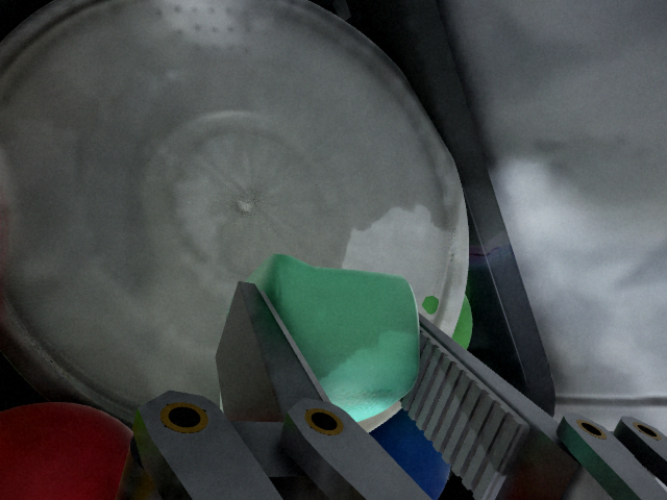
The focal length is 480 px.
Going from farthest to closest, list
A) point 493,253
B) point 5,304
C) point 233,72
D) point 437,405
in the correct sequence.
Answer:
1. point 493,253
2. point 233,72
3. point 5,304
4. point 437,405

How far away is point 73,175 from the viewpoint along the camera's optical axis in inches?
7.21

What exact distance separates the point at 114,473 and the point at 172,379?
49 mm

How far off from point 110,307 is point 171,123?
0.277 ft

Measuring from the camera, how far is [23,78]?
180 mm

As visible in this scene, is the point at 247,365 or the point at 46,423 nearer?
the point at 247,365

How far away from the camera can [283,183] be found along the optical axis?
0.227m

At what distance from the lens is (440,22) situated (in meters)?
0.243

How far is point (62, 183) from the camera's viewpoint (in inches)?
7.08

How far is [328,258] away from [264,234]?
0.032 m

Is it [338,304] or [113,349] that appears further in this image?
[113,349]

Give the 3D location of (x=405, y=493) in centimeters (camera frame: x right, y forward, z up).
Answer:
(0.9, 6.1, -3.1)

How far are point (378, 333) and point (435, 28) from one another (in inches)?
7.11

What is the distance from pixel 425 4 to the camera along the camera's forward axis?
0.241 m

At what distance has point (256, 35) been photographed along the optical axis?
0.768 feet

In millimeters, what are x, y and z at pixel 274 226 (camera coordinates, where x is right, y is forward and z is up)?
(-27, 219, 11)

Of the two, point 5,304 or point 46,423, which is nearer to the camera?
point 46,423

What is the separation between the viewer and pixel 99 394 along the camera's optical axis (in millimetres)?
161

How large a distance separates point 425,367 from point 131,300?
11.2 cm

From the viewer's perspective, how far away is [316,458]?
63 mm

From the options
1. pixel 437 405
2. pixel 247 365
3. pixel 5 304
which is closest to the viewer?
pixel 247 365

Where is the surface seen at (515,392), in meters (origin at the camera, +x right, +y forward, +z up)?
(0.044, 0.116, -0.034)

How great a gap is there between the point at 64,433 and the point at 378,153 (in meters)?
0.182
